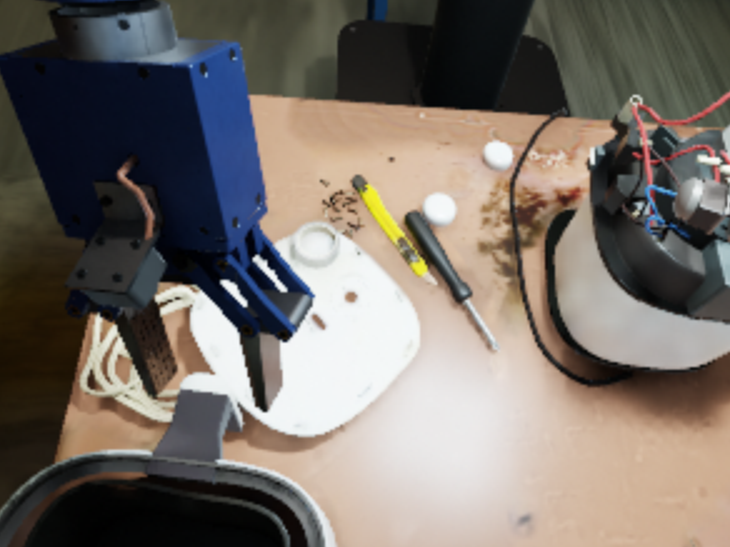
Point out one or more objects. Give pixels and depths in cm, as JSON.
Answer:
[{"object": "coiled white cable", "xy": [138, 403], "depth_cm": 53.4}]

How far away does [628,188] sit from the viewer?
0.452m

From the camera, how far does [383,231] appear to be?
2.091 ft

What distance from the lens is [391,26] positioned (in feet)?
4.086

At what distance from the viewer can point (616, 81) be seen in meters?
1.769

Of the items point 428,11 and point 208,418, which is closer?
point 208,418

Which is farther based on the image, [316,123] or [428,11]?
[428,11]

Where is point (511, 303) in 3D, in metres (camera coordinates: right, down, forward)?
(0.158, 0.031, 0.608)

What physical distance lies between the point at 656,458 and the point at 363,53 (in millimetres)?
958

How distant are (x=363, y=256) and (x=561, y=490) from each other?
0.294 metres

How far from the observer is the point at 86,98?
0.781ft

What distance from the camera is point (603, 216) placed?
0.491 m

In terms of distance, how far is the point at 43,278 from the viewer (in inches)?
52.55

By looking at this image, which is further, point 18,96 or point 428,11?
point 428,11

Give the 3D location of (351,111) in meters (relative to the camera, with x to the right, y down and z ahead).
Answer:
(-0.013, -0.203, 0.720)

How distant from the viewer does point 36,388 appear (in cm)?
122.7

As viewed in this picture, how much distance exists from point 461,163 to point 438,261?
0.153m

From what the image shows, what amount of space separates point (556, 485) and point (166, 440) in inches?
13.09
